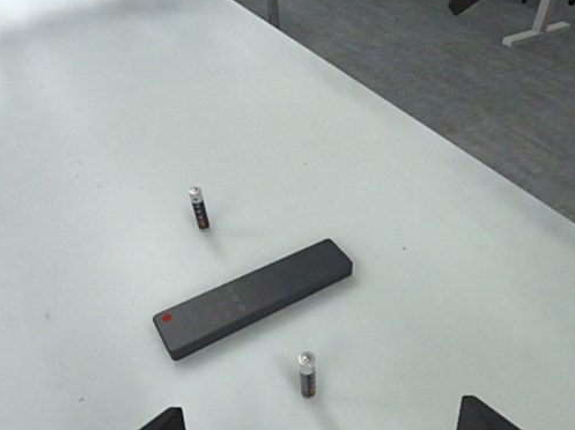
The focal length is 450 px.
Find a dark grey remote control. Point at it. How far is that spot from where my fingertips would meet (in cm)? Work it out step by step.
Where the fingertips would meet: at (323, 422), depth ≈ 11.1 cm
Dark grey remote control: at (181, 321), depth ≈ 31.5 cm
Forward = object depth - fingertip depth = 31.5 - 11.1 = 20.4 cm
Right of the fingertips ≈ -11.1 cm
Down from the fingertips ≈ 0.2 cm
Straight-line distance = √(forward² + right² + down²) = √(20.4² + (-11.1)² + 0.2²) = 23.2 cm
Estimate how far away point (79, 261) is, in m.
0.369
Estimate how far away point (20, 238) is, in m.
0.384
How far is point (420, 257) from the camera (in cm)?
38.6
